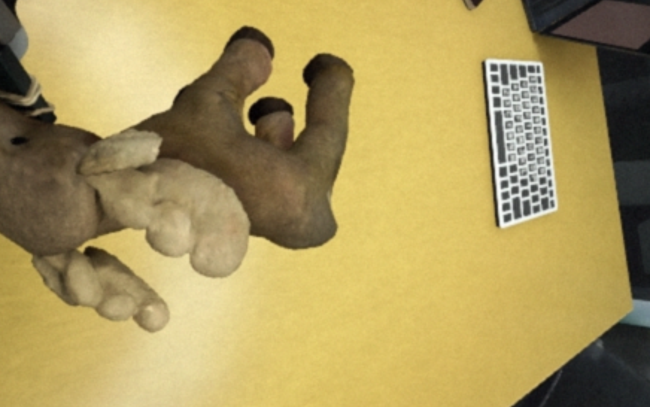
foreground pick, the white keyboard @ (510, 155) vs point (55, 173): point (55, 173)
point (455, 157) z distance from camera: 803 millimeters
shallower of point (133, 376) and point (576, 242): point (133, 376)
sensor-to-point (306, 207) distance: 222 millimeters
